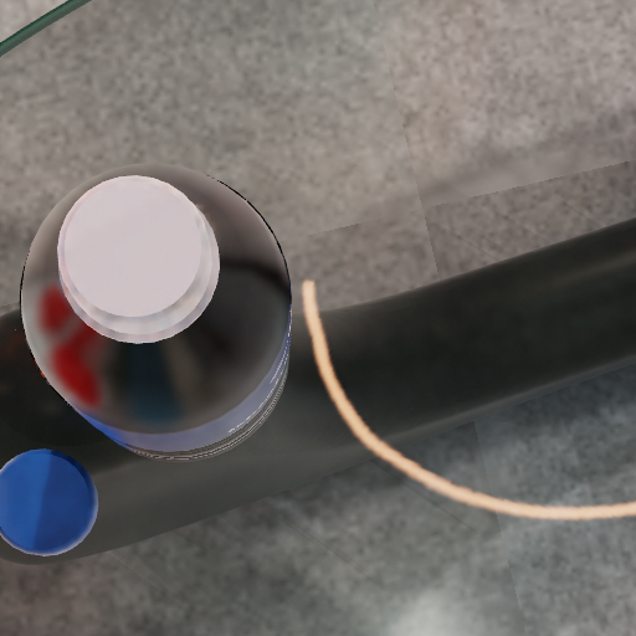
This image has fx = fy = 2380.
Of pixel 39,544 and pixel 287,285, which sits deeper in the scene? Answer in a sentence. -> Pixel 39,544 sits farther back.
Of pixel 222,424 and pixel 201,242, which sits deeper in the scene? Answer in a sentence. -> Pixel 222,424 sits farther back.
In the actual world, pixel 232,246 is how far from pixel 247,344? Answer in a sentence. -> It's about 2.4 cm.
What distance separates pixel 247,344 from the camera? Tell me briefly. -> About 52.0 cm from the camera.
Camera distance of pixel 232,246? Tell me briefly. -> About 50.8 cm from the camera.
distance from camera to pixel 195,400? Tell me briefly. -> 52.3 cm.
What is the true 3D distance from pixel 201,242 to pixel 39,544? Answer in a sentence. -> They're about 22.0 cm apart.
